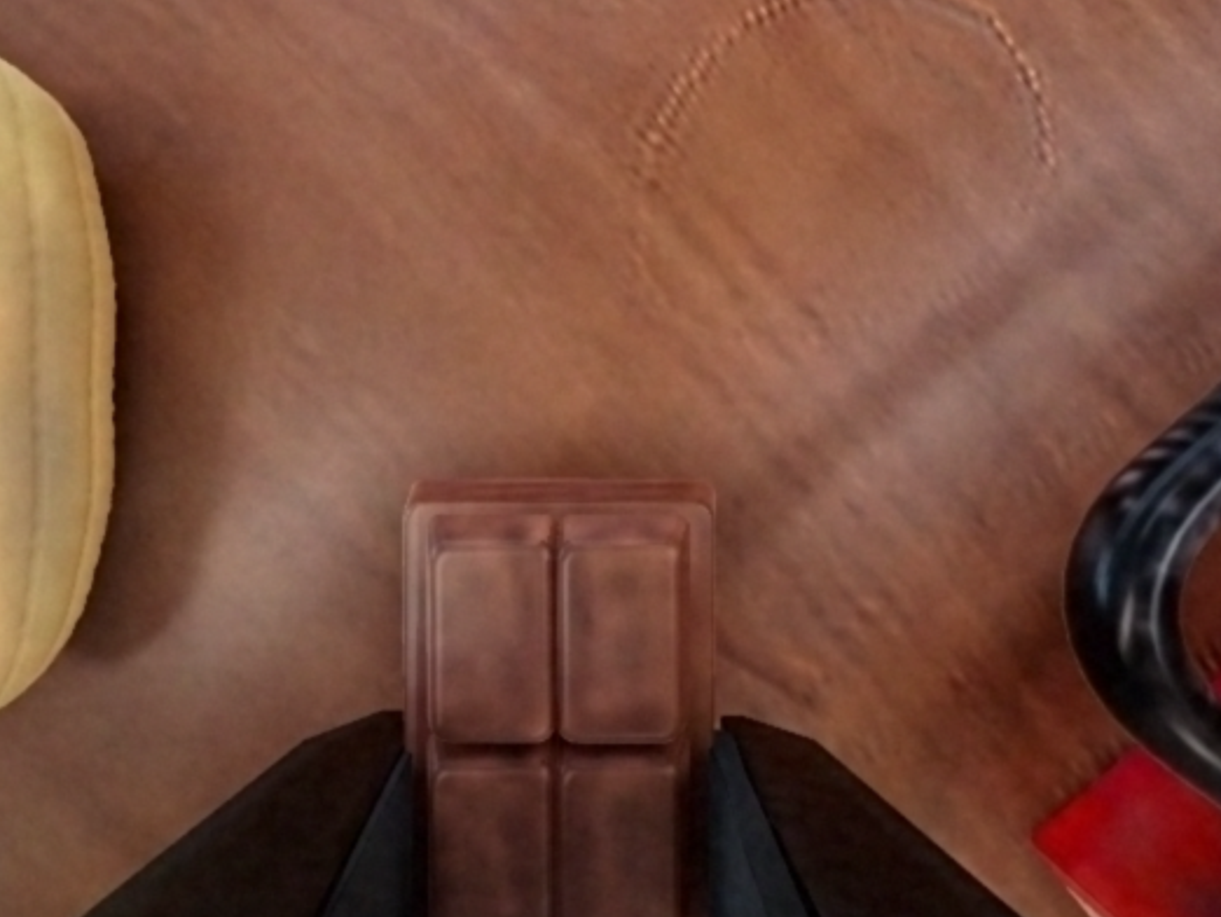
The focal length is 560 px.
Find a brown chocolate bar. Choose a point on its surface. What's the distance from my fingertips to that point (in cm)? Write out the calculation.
Where the fingertips would meet: at (563, 809), depth ≈ 6.2 cm
Brown chocolate bar: at (609, 887), depth ≈ 5.1 cm
Forward = object depth - fingertip depth = 5.1 - 6.2 = -1.1 cm
Right of the fingertips ≈ 0.5 cm
Down from the fingertips ≈ 0.0 cm
Straight-line distance = sqrt(forward^2 + right^2 + down^2) = sqrt((-1.1)^2 + 0.5^2 + 0.0^2) = 1.2 cm
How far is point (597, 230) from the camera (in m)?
0.09
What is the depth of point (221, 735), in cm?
9.0
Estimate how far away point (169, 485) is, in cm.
9.0
